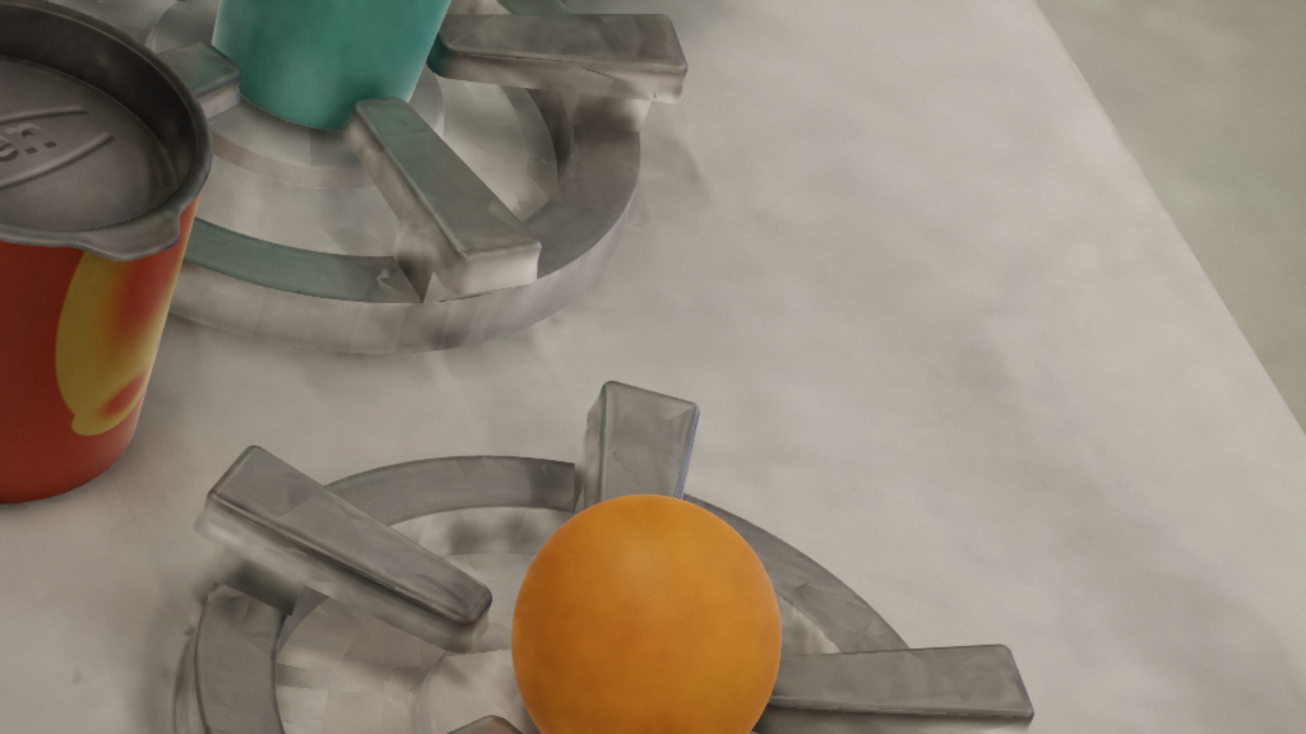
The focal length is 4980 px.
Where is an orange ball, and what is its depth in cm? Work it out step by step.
Location: (695, 651)
Edges: (514, 614), (779, 614)
Apparent span = 779 − 514 = 265 px
True span ≈ 4.1 cm
Distance from the camera = focal length × true span / apparent span = 4980 × 4.1 / 265 = 77.0 cm
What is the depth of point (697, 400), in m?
0.89
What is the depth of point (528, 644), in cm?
77.5
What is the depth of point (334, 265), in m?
0.87
